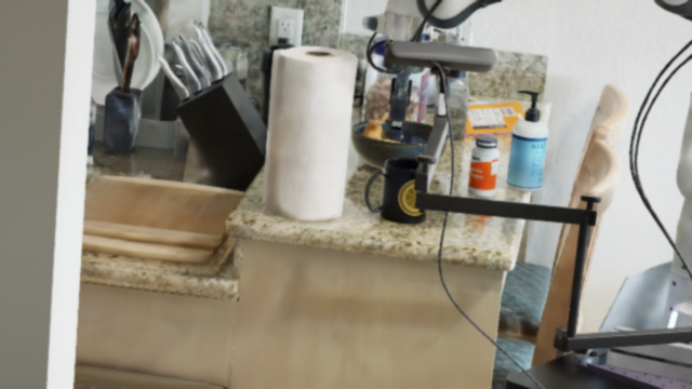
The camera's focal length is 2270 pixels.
Could you estimate how far the light wooden cutting board seen at x=183, y=253 is from the camera? Maybe 4.01m.
How far does the point at x=199, y=183 lie from the point of view of this shot? I'd estimate 4.48m.
From the camera's point of view, is the point at x=357, y=55 or the blue pump bottle seen at x=532, y=133 farther away? It's the point at x=357, y=55.
What is the distance between the camera and the white paper towel roll seen at x=308, y=118? I'd say 3.87m.
What's the depth to the point at x=252, y=236? Close to 3.89m.
Can you measure the blue pump bottle seen at x=532, y=133 to the light wooden cutting board seen at x=183, y=253? 0.70m or so.
